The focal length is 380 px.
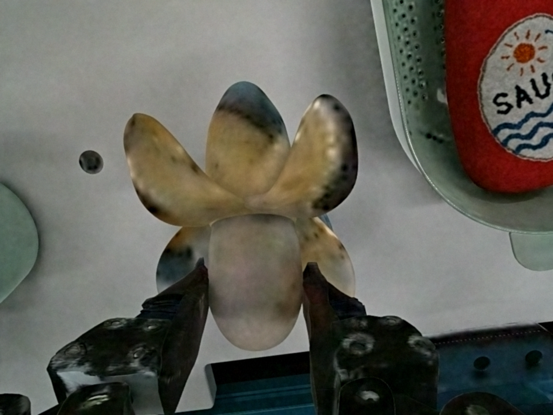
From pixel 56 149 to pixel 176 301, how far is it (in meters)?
0.249

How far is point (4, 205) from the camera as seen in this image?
0.298m

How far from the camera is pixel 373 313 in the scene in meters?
0.355

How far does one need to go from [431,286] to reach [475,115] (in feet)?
0.554

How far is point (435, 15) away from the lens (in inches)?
10.79

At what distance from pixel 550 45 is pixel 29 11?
0.345m

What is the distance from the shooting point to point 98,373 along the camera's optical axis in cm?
8.6

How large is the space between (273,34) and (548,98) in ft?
0.601

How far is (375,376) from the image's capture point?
9.3 cm

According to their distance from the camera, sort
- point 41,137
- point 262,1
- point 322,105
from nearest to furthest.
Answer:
point 322,105
point 262,1
point 41,137

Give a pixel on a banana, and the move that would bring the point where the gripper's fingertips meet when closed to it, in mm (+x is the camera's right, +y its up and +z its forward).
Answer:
[243,199], offset (-4, 33, -15)

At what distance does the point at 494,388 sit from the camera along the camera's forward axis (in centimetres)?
35.9

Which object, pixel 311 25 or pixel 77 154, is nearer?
pixel 311 25

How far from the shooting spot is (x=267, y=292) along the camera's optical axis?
137 mm

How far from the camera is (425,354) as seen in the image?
3.74 inches

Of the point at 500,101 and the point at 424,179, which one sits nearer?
the point at 500,101

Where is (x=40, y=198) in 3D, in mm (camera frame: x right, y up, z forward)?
(-201, 8, 325)

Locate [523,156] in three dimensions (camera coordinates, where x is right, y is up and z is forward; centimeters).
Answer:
(14.8, 3.1, 22.9)
